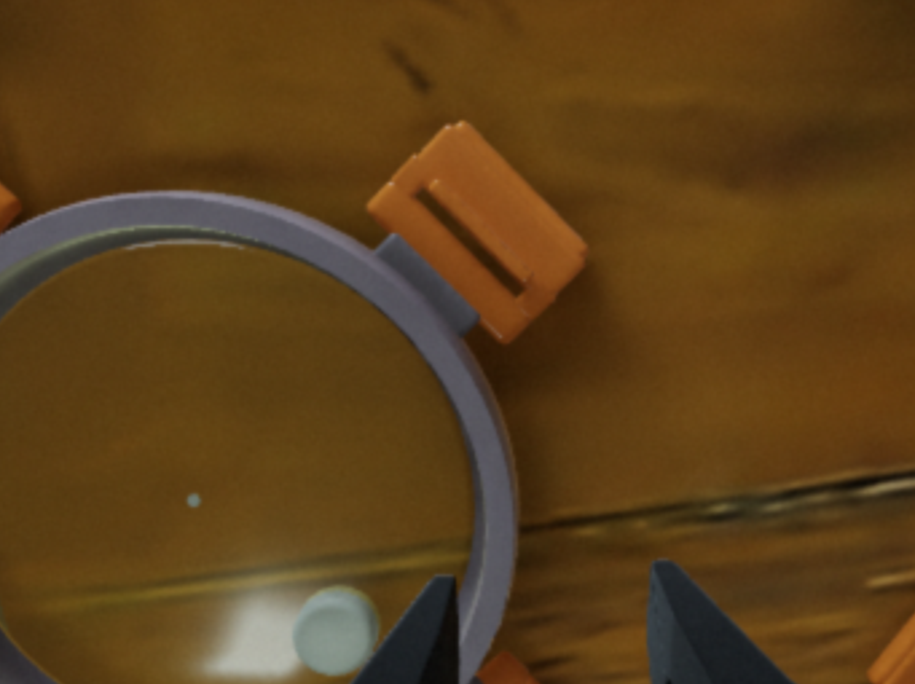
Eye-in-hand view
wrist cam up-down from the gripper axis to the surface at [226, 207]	Up 0.043 metres
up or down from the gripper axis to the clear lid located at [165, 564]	Down
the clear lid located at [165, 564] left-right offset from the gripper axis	Left 0.073 metres
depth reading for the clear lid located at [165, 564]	0.153 metres
